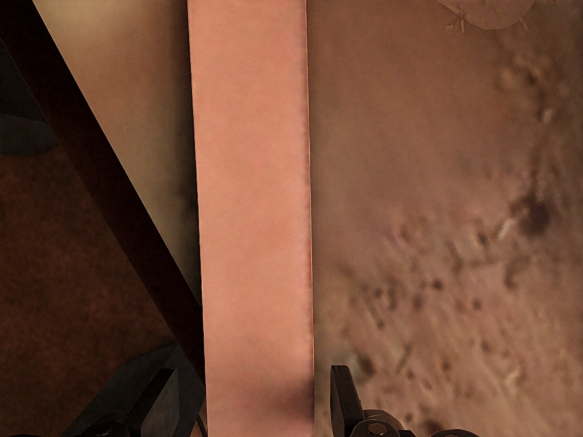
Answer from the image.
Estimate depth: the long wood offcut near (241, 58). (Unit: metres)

0.134 m

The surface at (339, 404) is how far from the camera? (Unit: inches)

5.0 in

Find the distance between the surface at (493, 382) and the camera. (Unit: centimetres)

16.4 cm

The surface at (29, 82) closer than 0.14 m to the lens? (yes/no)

no

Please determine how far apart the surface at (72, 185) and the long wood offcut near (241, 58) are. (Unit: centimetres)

85.3 cm

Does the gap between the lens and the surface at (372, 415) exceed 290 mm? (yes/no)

no

